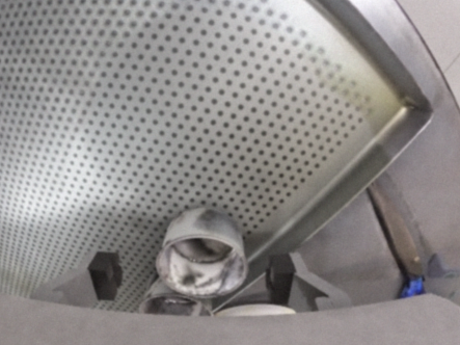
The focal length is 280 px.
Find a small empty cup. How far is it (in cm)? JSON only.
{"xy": [207, 256], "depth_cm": 15.4}
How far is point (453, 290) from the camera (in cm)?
18.7
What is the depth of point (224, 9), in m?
0.089
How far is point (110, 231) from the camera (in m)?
0.148
